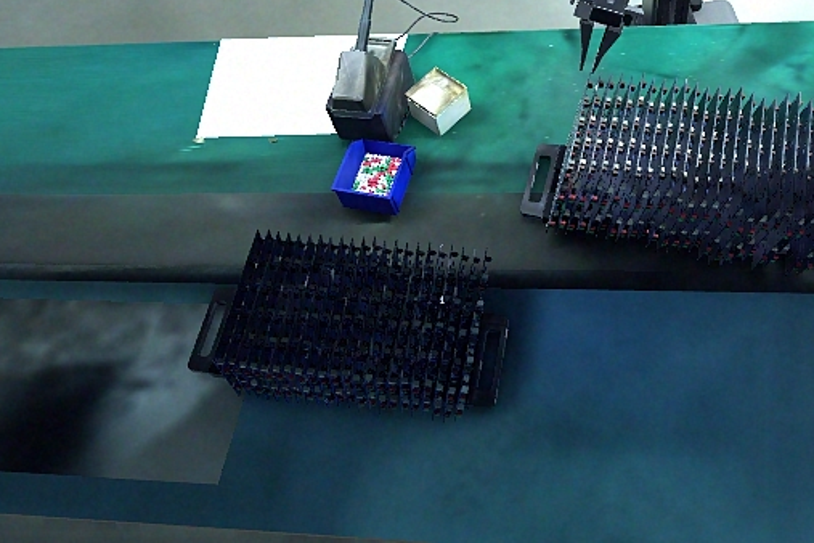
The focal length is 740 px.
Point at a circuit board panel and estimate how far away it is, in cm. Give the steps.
Position in the image: (585, 103)
Edges: (551, 227), (590, 82)
Span in the image = √((590 - 551)² + (227 - 82)²) = 150 px
Physical span ≈ 23.3 cm
Distance from the camera = focal length × physical span / span in the image = 740 × 23.3 / 150 = 114.9 cm
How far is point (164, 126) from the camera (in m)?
1.434
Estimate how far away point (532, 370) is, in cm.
110.7
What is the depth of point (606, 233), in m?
1.204
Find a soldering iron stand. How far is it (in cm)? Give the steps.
Position in the image: (365, 69)
Edges: (337, 67), (383, 82)
Span in the image = √((383 - 337)² + (82 - 67)²) = 48 px
Physical span ≈ 8.2 cm
Distance from the camera = focal length × physical span / span in the image = 740 × 8.2 / 48 = 126.4 cm
